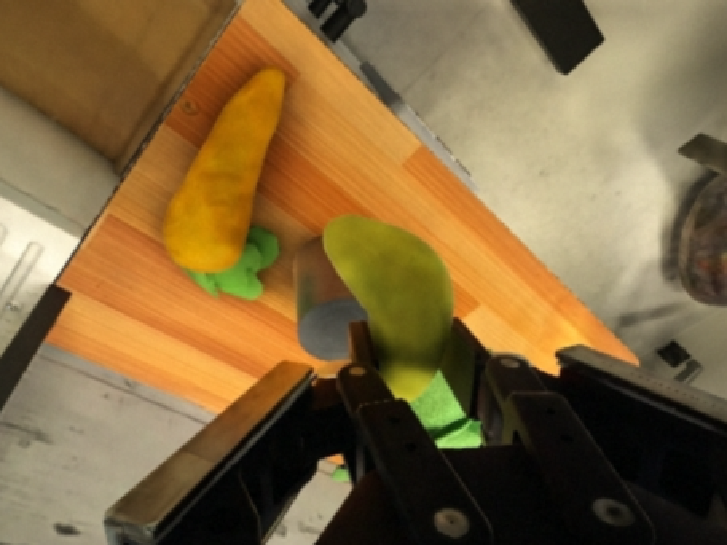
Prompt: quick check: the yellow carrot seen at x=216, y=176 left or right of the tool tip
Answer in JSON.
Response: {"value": "left"}

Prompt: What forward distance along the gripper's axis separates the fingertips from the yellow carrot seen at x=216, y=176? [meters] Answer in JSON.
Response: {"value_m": 0.057}

